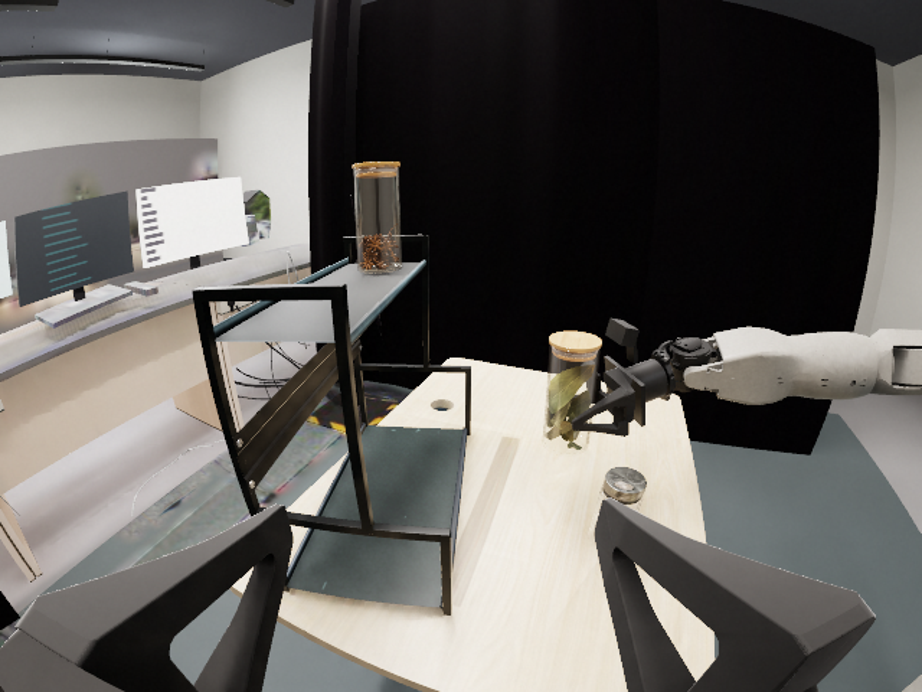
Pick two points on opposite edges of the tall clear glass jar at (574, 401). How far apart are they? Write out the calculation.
Physical span ≈ 6.2 cm
Edge pixels: (546, 398), (593, 404)
Span in the image = √((593 - 546)² + (404 - 398)²) = 47 px
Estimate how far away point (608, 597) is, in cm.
9.4
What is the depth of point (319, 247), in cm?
171.4
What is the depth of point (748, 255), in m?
1.453
